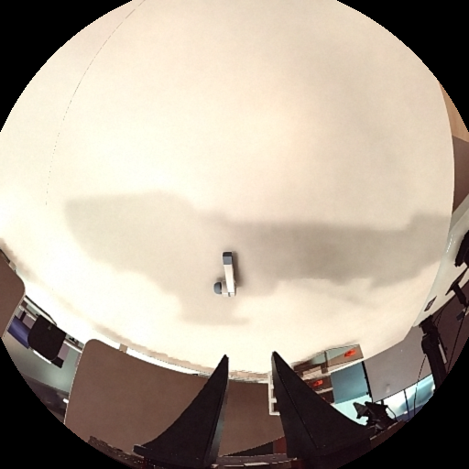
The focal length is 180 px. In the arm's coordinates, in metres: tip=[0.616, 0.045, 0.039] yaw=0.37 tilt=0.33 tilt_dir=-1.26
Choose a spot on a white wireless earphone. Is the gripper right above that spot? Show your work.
White wireless earphone: at (228, 289)
Where the gripper would land: (247, 288)
Gap right in the picture ≈ -0.015 m
Gap up in the picture ≈ 0.014 m
Picture right, in the arm's axes = (cos(yaw), sin(yaw)) = (cos(0.37), sin(0.37)) = (0.932, 0.362)
Picture up, in the arm's axes = (-sin(yaw), cos(yaw)) = (-0.362, 0.932)
Move = gap right × picture right + gap up × picture up = -0.015 × (0.932, 0.362) + 0.014 × (-0.362, 0.932) = (-0.019, 0.008) m
New position = tip + move = (0.616, 0.045) + (-0.019, 0.008) = (0.597, 0.053) m
Distance to move = √((-0.019)² + 0.008²) = 0.021 m
Lined up (within 0.02 m)? 0.021 ≥ 0.02, so no
